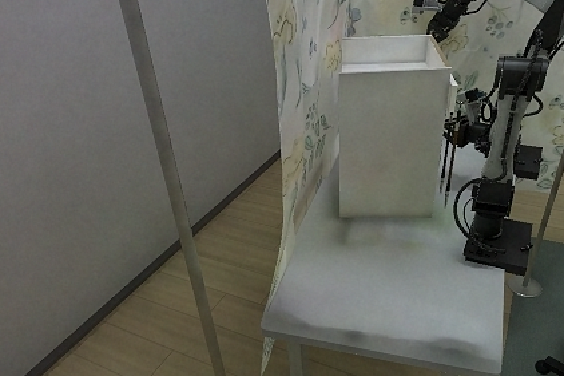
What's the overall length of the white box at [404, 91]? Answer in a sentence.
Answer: I make the white box at [404, 91] about 50.2 centimetres.
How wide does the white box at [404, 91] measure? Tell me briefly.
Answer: The white box at [404, 91]: about 24.1 centimetres.
